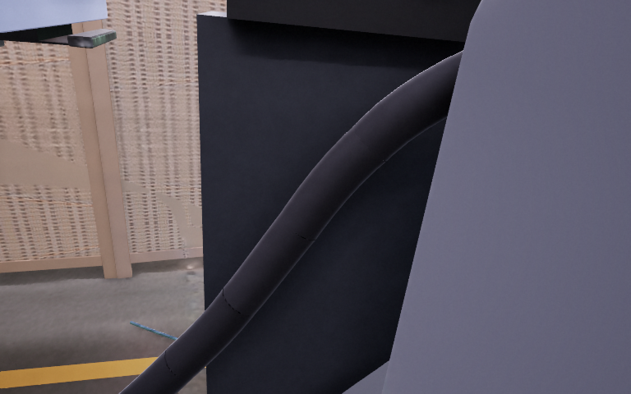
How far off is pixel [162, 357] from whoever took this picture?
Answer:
0.144m
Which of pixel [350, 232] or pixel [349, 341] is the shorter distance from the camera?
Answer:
pixel [350, 232]
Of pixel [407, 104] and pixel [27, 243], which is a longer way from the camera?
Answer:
pixel [27, 243]
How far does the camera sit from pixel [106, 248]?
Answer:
1.104m
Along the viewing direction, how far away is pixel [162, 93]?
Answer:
0.982m
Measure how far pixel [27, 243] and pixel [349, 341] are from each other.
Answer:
1.141m
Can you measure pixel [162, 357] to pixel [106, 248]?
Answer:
1.101m
